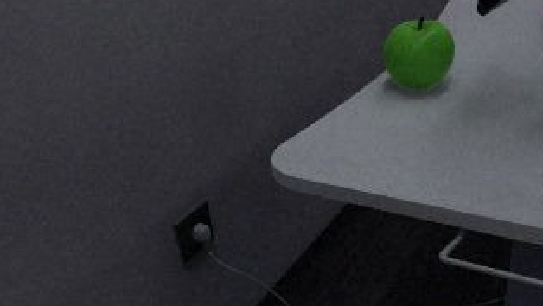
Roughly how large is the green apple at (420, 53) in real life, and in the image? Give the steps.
Real size ≈ 7.6 cm
Endpoints: (384, 53), (454, 53)
Size in pixels = 454 − 384 = 70 px
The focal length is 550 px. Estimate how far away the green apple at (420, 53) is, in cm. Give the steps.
Distance = focal length × real size ÷ size in pixels = 550 × 7.6 ÷ 70 = 59.7 cm
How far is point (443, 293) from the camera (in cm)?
128.0
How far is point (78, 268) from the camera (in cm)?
79.0
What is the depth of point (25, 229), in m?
0.703
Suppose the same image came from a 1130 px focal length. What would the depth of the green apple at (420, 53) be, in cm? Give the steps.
Distance = focal length × real size ÷ size in pixels = 1130 × 7.6 ÷ 70 = 122.7 cm
